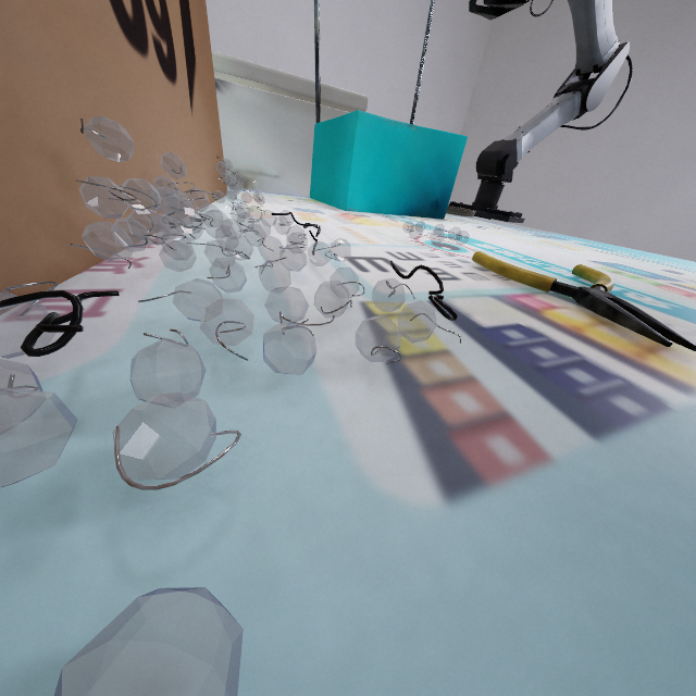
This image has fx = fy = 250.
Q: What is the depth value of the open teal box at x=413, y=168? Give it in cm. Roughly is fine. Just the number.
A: 38
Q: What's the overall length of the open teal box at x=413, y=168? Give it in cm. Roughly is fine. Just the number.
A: 24
